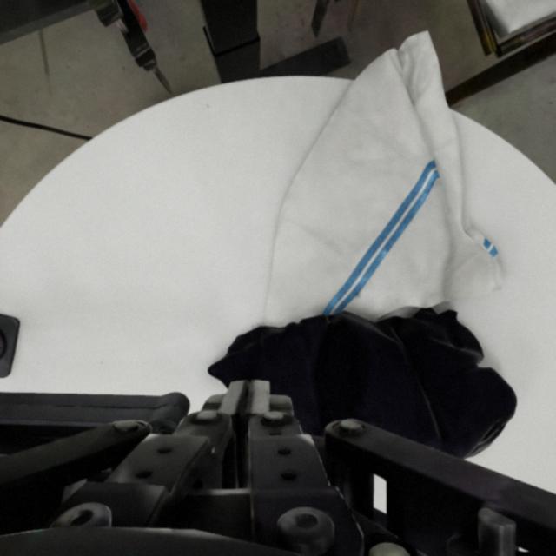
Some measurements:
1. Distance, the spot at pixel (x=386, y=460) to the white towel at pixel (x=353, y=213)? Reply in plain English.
The distance of the spot at pixel (x=386, y=460) from the white towel at pixel (x=353, y=213) is about 0.440 metres.
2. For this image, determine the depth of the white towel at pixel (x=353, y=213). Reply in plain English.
The z-distance from the camera to the white towel at pixel (x=353, y=213) is 0.508 metres.
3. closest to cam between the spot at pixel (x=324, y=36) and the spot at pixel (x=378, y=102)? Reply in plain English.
Comparing the spot at pixel (x=324, y=36) with the spot at pixel (x=378, y=102), the nearer to the camera is the spot at pixel (x=378, y=102).
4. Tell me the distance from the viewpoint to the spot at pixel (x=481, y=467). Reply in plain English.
The range from the camera to the spot at pixel (x=481, y=467) is 0.082 metres.
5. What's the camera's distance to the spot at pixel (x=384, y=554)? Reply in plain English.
From where the picture was taken, the spot at pixel (x=384, y=554) is about 0.061 metres away.
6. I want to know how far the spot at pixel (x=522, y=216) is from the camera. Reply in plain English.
The estimated depth of the spot at pixel (x=522, y=216) from the camera is 0.541 metres.
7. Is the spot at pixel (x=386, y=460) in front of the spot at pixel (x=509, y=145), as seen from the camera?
yes
